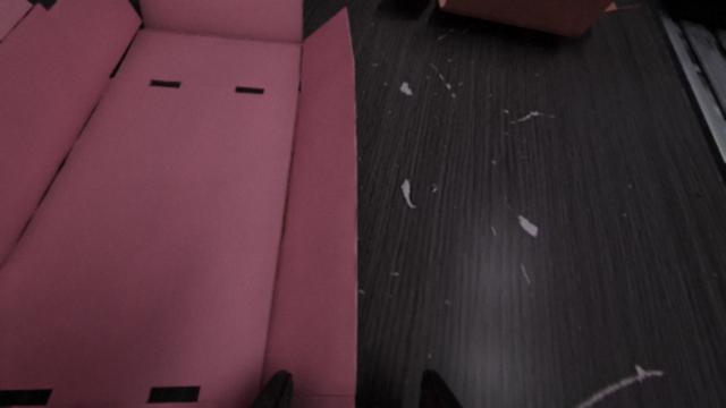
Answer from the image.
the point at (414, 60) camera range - 202mm
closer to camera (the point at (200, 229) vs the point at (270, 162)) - The point at (200, 229)
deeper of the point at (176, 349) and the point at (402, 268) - The point at (402, 268)
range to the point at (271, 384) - 83mm
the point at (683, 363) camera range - 123mm
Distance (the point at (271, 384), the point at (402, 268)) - 67mm
